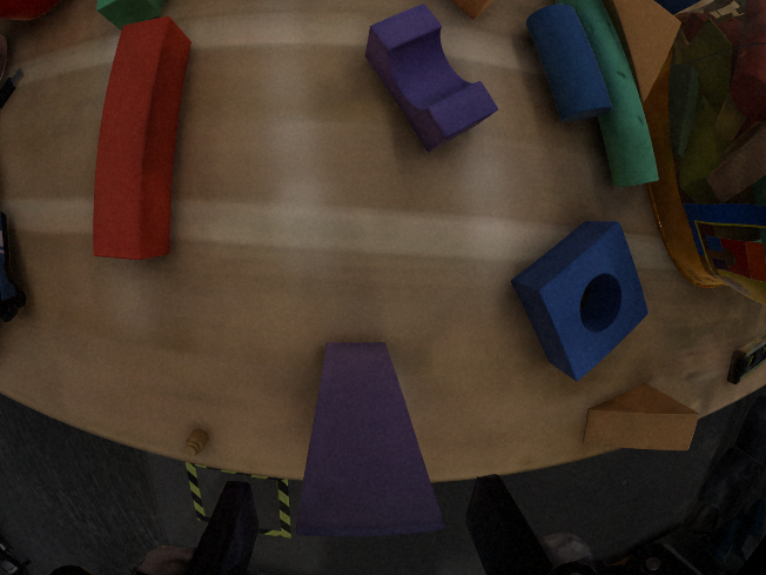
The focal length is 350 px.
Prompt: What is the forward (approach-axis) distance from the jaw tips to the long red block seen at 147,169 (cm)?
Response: 9.7 centimeters

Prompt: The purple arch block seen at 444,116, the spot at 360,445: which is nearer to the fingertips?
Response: the spot at 360,445

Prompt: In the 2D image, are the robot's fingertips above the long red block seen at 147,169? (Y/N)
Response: N

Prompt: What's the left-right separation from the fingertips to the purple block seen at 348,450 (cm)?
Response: 0.4 centimeters left

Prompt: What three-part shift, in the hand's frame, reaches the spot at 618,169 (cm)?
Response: 18.5 centimeters right, 11.9 centimeters up, 11.1 centimeters forward

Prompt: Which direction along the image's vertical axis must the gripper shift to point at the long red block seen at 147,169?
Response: up

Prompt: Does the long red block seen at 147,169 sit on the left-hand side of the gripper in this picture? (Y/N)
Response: Y

